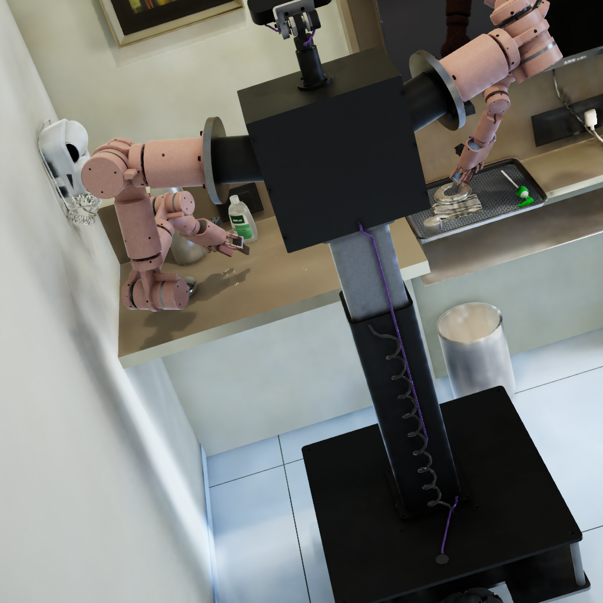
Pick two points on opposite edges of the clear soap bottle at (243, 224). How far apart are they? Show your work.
Real span ≈ 13.8 cm
Opposite edges: (233, 195), (249, 242)
Span in the image = √((249 − 233)² + (242 − 195)²) = 50 px
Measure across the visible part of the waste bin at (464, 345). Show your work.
Real span ≈ 19.5 cm
Opposite edges: (444, 359), (508, 347)
Span in the image = √((508 − 444)² + (359 − 347)²) = 65 px
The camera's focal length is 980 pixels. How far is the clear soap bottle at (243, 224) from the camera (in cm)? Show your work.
Depth = focal length × real span / span in the image = 980 × 13.8 / 50 = 270.5 cm
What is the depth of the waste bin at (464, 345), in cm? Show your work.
Depth = focal length × real span / span in the image = 980 × 19.5 / 65 = 294.0 cm
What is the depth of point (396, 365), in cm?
209.7
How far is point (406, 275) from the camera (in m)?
2.396
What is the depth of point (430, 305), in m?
3.065
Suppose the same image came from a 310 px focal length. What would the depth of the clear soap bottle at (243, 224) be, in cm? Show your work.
Depth = focal length × real span / span in the image = 310 × 13.8 / 50 = 85.6 cm
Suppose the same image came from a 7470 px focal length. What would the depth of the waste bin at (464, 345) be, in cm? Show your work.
Depth = focal length × real span / span in the image = 7470 × 19.5 / 65 = 2241.0 cm
